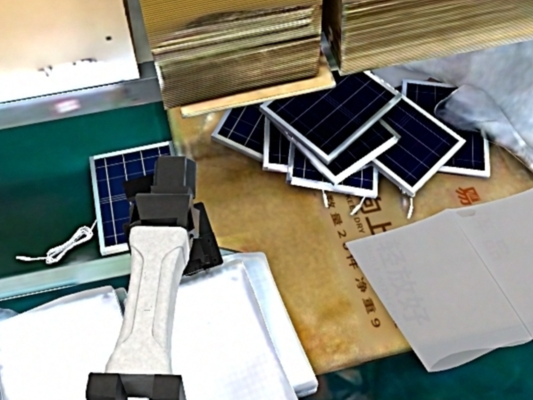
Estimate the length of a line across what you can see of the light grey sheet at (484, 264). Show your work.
True size ≈ 26.1 cm
Edge pixels: (467, 207), (509, 346)
Apparent size = sqrt((509 - 467)^2 + (346 - 207)^2) = 145 px
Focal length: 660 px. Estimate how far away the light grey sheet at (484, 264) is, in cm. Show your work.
Depth = focal length * true size / apparent size = 660 * 26.1 / 145 = 118.8 cm
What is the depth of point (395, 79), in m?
1.376
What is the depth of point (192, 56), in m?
0.747
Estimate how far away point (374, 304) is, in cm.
110.2
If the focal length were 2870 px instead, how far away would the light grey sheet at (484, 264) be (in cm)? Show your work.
Depth = focal length * true size / apparent size = 2870 * 26.1 / 145 = 516.6 cm
